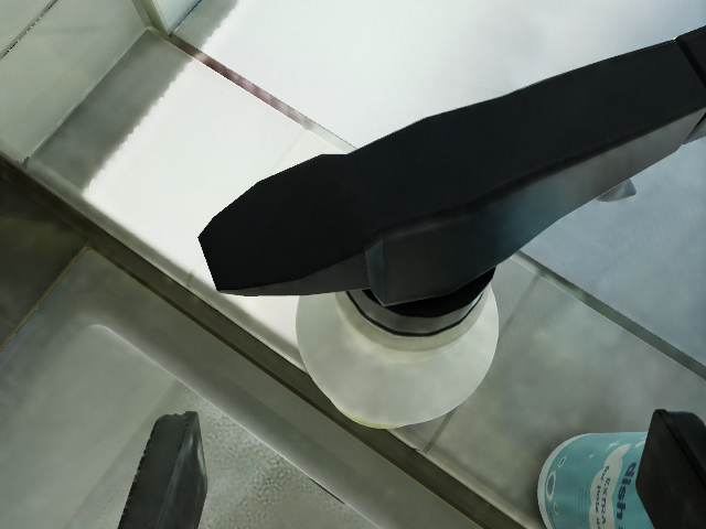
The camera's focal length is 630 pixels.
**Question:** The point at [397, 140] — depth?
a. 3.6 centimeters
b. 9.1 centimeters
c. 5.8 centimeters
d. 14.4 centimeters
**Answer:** b

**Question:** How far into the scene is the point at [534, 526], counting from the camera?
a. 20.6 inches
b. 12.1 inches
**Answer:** b

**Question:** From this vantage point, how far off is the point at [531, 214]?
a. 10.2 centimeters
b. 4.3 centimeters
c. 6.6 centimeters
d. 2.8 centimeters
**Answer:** a

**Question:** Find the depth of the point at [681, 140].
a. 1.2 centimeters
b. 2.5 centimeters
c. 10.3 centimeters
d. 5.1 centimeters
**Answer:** c

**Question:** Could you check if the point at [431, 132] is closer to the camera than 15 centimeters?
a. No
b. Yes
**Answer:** b

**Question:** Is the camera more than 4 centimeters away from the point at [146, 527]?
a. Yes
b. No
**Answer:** a

